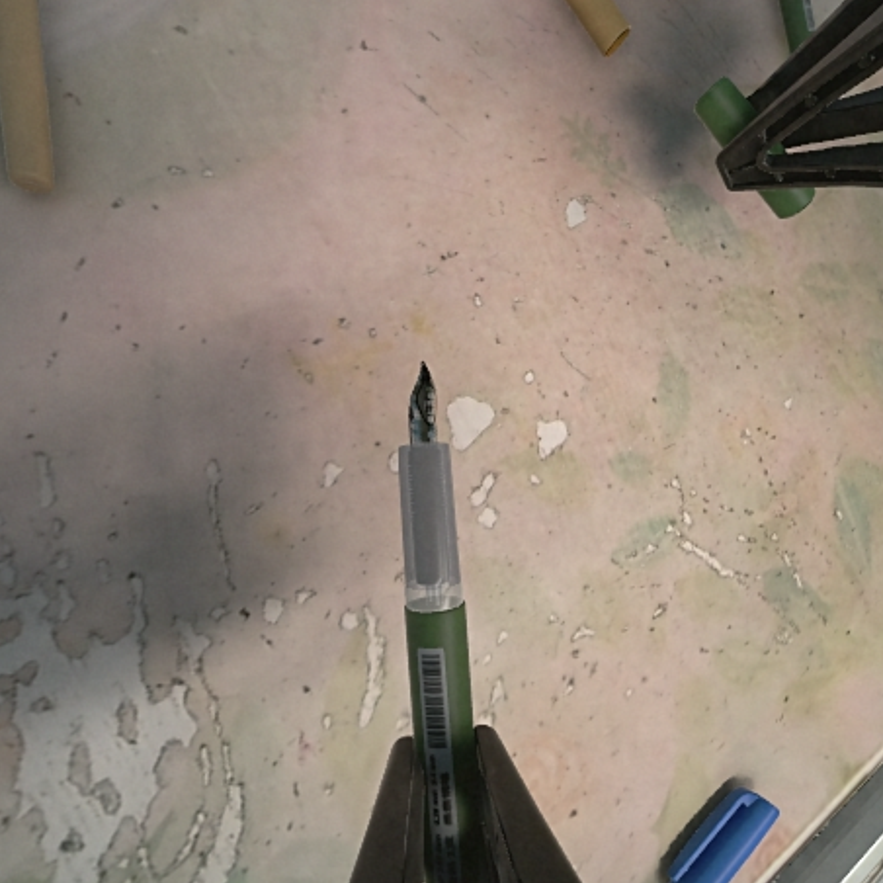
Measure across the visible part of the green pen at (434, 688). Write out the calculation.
Actual size ≈ 1.1 cm
Edge pixels: (410, 690), (470, 686)
Size in the image = sqrt((470 - 410)^2 + (690 - 686)^2) = 60 px
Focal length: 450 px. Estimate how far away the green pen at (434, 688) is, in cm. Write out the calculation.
Distance from the camera = focal length * actual size / size in the image = 450 * 1.1 / 60 = 8.3 cm
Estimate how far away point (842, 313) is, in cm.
22.9
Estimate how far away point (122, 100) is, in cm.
14.3
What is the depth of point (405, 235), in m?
0.167
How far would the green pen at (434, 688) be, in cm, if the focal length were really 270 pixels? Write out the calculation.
Distance from the camera = focal length * actual size / size in the image = 270 * 1.1 / 60 = 5.0 cm
